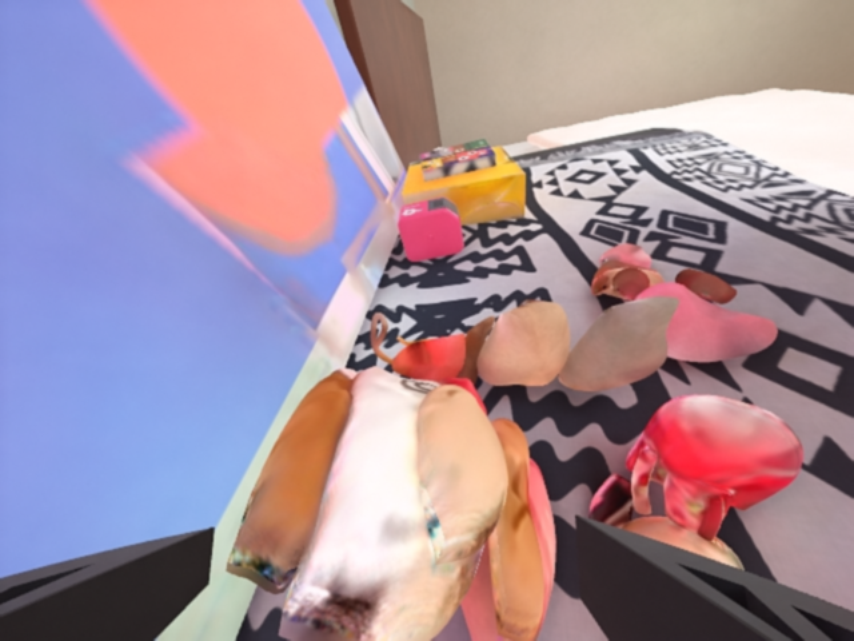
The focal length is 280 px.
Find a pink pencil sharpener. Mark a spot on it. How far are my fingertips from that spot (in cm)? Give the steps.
Where the fingertips would meet: at (392, 554), depth: about 5.7 cm
Pink pencil sharpener: at (443, 237), depth: about 35.5 cm
Ahead = object depth - fingertip depth = 35.5 - 5.7 = 29.8 cm
Right of the fingertips: about 2.8 cm
Down from the fingertips: about -15.5 cm
Distance = sqrt(ahead^2 + right^2 + down^2) = sqrt(29.8^2 + 2.8^2 + (-15.5)^2) = 33.7 cm
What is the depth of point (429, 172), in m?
0.42
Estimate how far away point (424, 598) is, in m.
0.07
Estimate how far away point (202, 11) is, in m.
0.21
